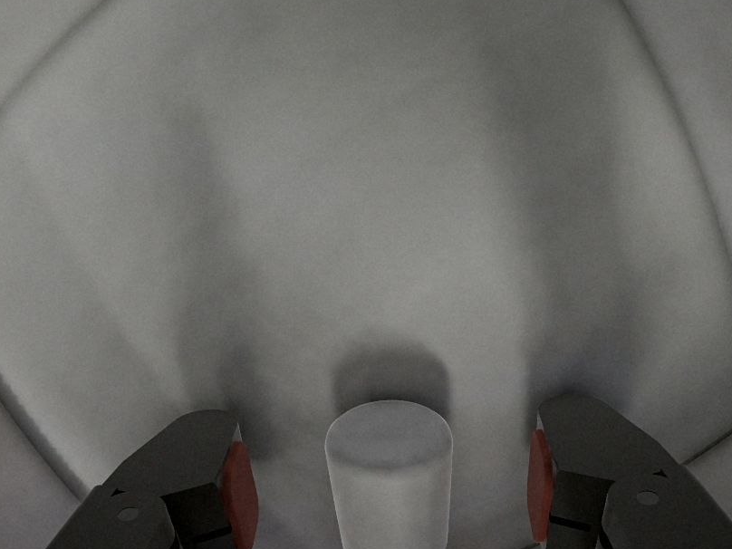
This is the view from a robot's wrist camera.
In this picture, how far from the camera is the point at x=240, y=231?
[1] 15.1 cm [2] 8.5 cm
1
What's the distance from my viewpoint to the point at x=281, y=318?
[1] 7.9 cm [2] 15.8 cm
2
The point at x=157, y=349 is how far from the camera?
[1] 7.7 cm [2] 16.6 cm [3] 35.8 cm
2
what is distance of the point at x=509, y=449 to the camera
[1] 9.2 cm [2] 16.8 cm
2
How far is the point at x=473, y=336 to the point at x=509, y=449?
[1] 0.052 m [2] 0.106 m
1
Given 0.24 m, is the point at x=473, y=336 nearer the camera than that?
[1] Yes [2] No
1
